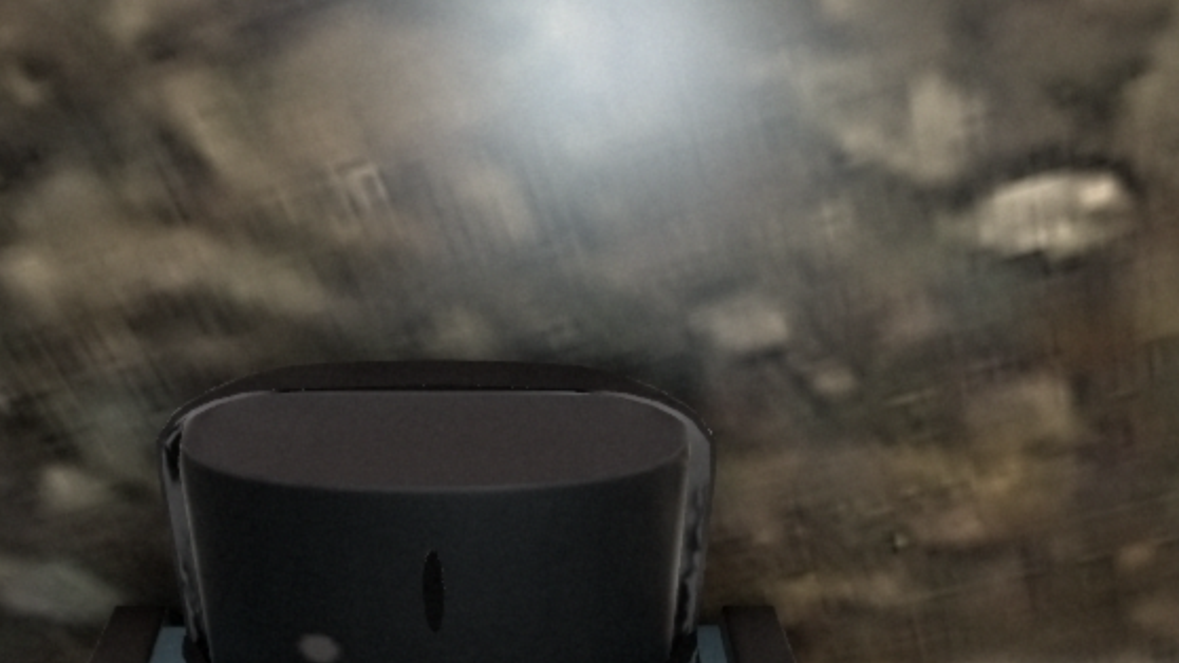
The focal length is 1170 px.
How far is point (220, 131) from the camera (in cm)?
7.5
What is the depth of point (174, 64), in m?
0.073
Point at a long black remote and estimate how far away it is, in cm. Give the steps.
Position in the image: (394, 590)
Opposite edges: (169, 535), (707, 535)
Apparent size = 707 - 169 = 538 px
True size ≈ 3.8 cm
Distance from the camera = focal length * true size / apparent size = 1170 * 3.8 / 538 = 8.3 cm
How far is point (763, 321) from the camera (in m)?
0.082
